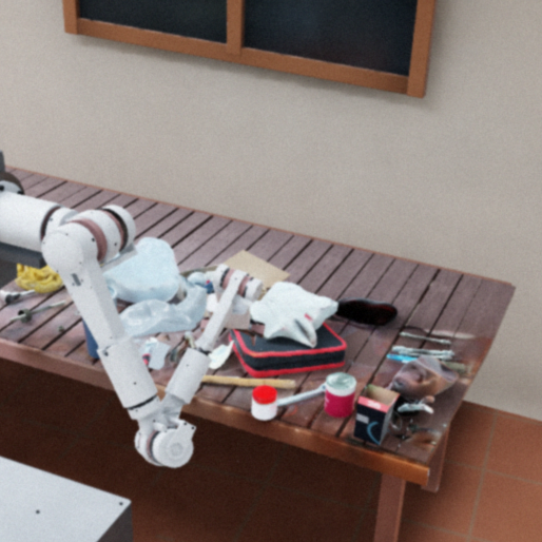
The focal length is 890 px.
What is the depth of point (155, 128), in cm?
333.1
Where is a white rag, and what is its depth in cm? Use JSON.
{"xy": [287, 311], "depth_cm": 220.4}
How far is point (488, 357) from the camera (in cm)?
328.5
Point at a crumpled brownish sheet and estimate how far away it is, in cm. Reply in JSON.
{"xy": [413, 379], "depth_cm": 206.3}
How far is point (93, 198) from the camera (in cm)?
301.0
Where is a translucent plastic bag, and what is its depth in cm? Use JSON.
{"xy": [137, 314], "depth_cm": 232.6}
